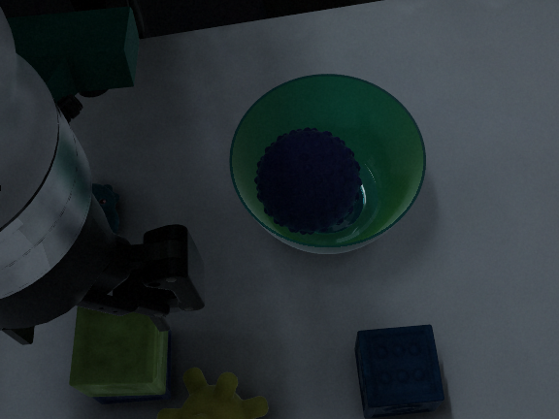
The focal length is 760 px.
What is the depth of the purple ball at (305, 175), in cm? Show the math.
True size ≈ 8.4 cm
Endpoints: (284, 133), (331, 226)
Apparent size = √((331 − 284)² + (226 − 133)²) = 104 px
Distance = focal length × true size ÷ apparent size = 760 × 8.4 ÷ 104 = 61.4 cm
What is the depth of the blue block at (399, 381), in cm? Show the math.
True size ≈ 6.7 cm
Endpoints: (393, 327), (404, 414)
Apparent size = √((404 − 393)² + (414 − 327)²) = 88 px
Distance = focal length × true size ÷ apparent size = 760 × 6.7 ÷ 88 = 57.9 cm
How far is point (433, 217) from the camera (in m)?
0.66
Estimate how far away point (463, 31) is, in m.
0.75
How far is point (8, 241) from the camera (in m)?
0.26
